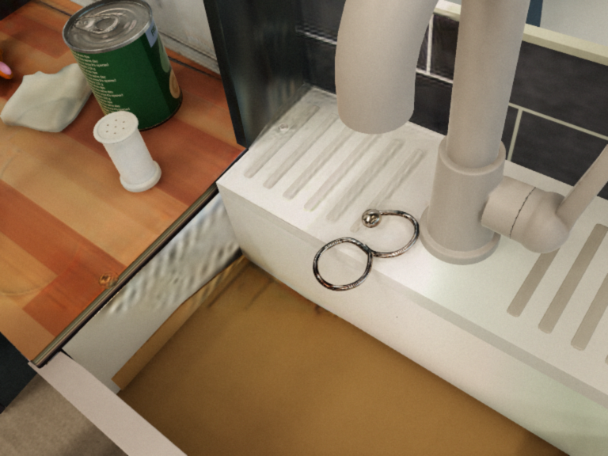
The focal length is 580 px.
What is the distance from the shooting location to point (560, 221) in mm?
291

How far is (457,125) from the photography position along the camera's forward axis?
0.914 feet

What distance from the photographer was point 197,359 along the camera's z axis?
438mm

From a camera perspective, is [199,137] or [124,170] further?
[199,137]

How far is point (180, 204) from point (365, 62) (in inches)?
9.93

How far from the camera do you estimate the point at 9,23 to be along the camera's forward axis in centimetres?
57.3

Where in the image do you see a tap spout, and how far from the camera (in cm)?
[378, 81], 17.8 cm

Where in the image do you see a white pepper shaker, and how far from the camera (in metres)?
[132,176], 0.402 metres

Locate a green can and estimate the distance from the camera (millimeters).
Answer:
[136, 69], 411 millimeters

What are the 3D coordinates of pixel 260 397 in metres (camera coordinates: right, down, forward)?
(-0.032, 0.122, 0.418)

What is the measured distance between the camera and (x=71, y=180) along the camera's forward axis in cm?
43.0

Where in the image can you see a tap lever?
[553, 214]

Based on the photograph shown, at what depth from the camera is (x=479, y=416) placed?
0.389 meters

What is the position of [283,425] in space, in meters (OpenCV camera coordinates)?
(-0.015, 0.137, 0.401)

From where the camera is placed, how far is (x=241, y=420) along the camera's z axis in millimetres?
409

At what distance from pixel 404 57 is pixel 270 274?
12.58 inches

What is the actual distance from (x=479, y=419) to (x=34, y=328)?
293mm

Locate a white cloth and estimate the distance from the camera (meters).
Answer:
(38, 97), 0.486 meters

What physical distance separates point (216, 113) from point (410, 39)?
0.302 meters

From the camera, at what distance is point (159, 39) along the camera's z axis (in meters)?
0.424

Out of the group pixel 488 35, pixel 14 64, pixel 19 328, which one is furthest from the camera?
pixel 14 64

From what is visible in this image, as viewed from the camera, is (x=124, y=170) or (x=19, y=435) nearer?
(x=124, y=170)
